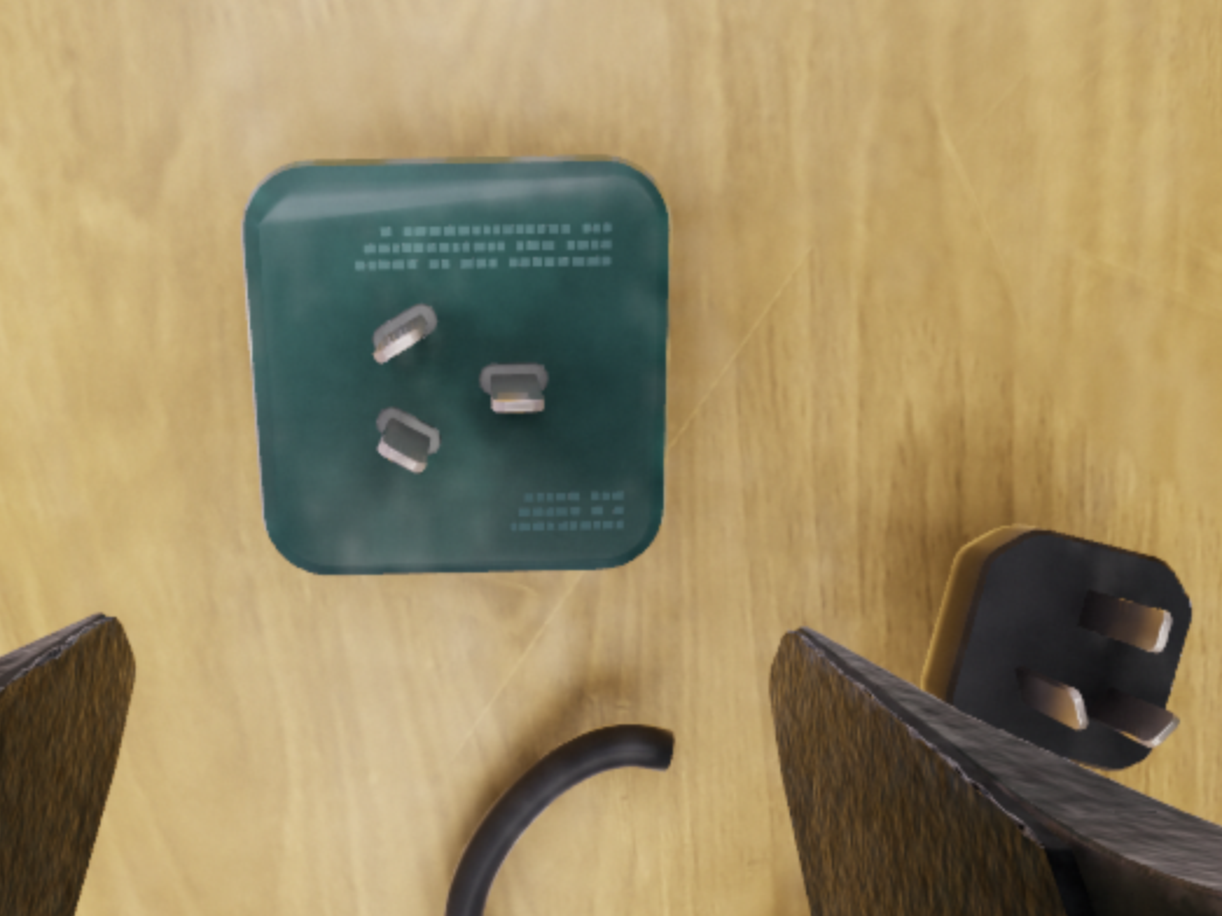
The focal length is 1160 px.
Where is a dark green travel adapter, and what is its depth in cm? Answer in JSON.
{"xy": [466, 286], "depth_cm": 15.2}
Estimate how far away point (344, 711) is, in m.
0.230
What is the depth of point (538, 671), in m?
0.229
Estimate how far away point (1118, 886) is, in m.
0.075
